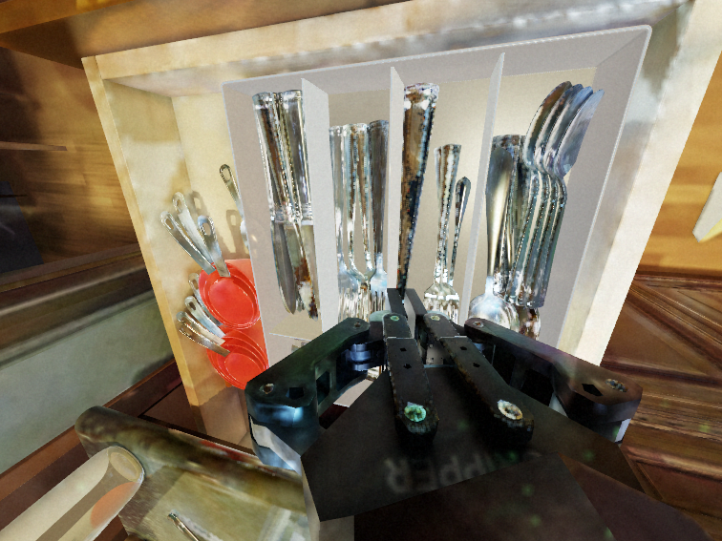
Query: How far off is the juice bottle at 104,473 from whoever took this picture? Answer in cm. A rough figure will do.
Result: 25 centimetres
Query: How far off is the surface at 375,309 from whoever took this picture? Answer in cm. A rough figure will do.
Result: 30 centimetres
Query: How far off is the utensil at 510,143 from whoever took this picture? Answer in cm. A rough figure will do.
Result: 20 centimetres
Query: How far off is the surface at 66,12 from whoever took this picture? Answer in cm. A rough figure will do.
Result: 18 centimetres
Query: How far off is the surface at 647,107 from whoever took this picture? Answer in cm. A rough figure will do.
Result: 15 centimetres
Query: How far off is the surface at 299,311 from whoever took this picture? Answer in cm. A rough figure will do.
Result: 33 centimetres
